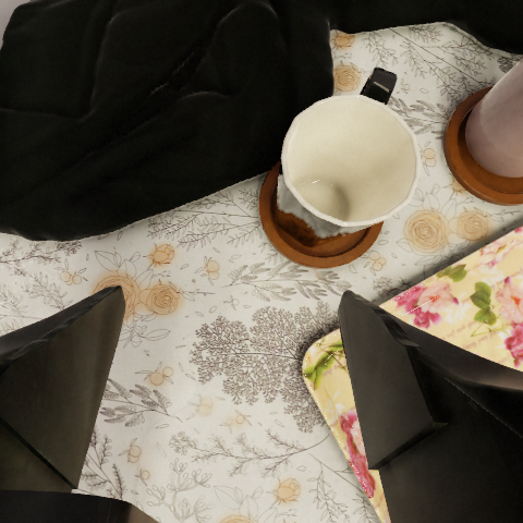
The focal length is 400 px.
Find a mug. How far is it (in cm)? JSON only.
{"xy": [352, 140], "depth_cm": 28.2}
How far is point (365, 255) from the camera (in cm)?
34.8
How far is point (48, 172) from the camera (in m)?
0.322
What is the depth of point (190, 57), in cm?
33.6
